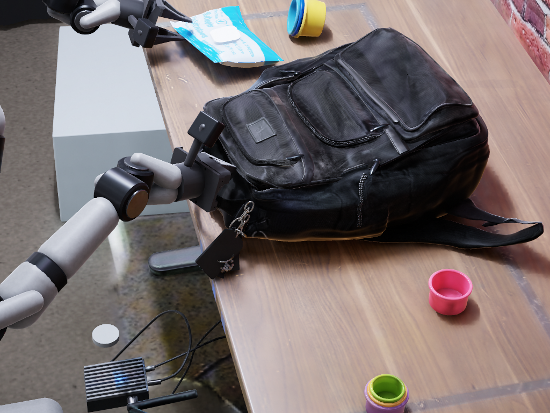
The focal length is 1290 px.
Input: Estimate the camera's range to the green round container at column 395, row 389. I need it in meters. Roughly is fine. Return JSON.
Output: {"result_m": 1.8}
Input: Calculate the distance from the green round container at column 395, row 389 to the yellow round container at column 315, row 11. I need it in meters. Roughly is fine. Return JSON.
Output: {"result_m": 0.9}
Input: In this picture, how far from the camera is the yellow round container at column 315, row 11 (meters)? Roughly is fine. Return JSON.
Output: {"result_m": 2.5}
Input: For this image, determine the depth of the pink round container at column 443, row 298. I need it in meters. Roughly is fine. Return JSON.
Output: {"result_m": 2.0}
Input: How much further from the camera does the light blue round container at column 295, row 17 appear to be than the spot at column 394, row 162 (meters)? Roughly is fine. Return JSON.
Output: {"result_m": 0.4}
Input: Check whether the spot at column 98, row 332 lies at a greater depth than the black backpack at column 340, row 116. Return JSON.
Output: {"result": true}
Input: What is the distance between the camera and the spot at column 275, row 88 (meters)? Roughly is fine. Return JSON.
Output: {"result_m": 2.2}
Input: Order the spot at column 43, row 83 and the spot at column 542, row 308 by distance to the camera: which is closest? Return JSON.
Output: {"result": "spot at column 542, row 308"}
